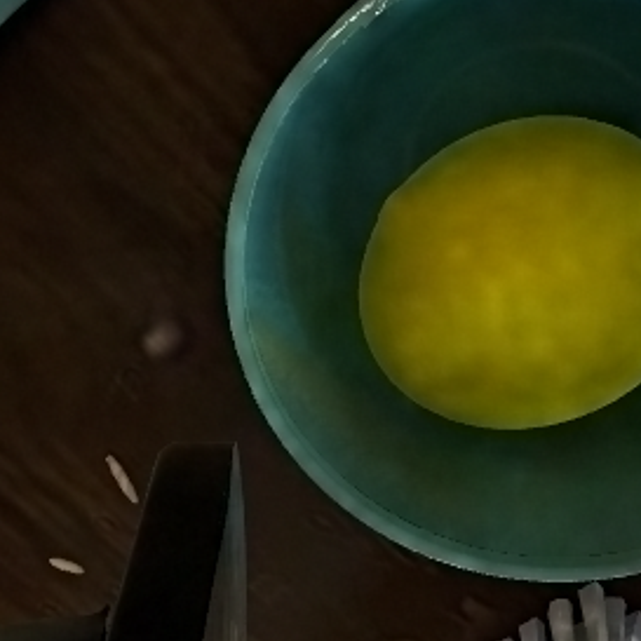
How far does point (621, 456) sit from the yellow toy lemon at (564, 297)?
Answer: About 4.1 centimetres
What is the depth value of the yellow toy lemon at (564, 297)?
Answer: About 24.8 centimetres
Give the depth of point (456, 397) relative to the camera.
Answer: About 26.1 centimetres
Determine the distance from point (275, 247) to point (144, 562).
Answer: About 13.7 centimetres
